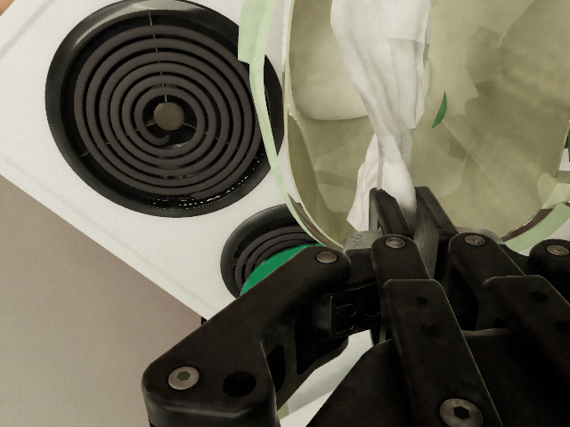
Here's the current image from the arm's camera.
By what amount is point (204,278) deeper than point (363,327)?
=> 51.5 centimeters behind.
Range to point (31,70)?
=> That's 46.5 centimeters.
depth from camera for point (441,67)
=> Looks like 44.5 centimeters.
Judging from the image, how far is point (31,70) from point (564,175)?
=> Roughly 47.4 centimeters.
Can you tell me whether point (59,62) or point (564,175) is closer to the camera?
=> Point (564,175) is in front.
